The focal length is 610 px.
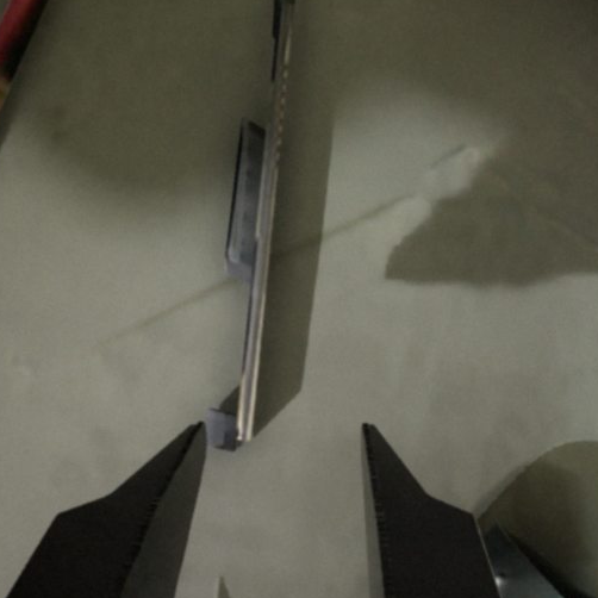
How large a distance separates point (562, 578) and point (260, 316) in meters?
0.114

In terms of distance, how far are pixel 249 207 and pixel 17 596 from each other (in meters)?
0.115

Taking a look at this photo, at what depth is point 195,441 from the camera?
108mm

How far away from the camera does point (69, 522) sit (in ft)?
0.267

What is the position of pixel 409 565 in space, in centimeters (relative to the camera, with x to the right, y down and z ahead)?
(1.3, 3.2, 7.2)

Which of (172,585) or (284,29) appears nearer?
(172,585)

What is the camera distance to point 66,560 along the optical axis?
75 millimetres

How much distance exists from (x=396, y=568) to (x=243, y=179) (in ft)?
0.390

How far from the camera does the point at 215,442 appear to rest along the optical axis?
0.530 ft

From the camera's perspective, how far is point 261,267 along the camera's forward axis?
6.26 inches

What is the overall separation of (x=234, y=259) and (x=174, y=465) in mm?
78

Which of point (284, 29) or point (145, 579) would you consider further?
point (284, 29)

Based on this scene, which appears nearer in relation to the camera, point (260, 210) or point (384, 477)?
point (384, 477)

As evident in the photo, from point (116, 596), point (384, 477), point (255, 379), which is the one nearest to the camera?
point (116, 596)

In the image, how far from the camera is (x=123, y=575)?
0.072m

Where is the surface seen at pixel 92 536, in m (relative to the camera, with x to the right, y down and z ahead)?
(-0.026, 0.030, 0.079)

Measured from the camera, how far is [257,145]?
171 millimetres

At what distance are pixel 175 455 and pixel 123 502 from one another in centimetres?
1.6

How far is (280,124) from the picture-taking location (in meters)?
0.162

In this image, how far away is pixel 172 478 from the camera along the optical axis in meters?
0.092

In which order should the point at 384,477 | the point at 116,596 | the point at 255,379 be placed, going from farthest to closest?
the point at 255,379, the point at 384,477, the point at 116,596

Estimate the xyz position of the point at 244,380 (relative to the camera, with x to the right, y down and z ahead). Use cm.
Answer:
(-1.4, 2.1, 15.8)

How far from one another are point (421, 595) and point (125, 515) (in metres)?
0.039
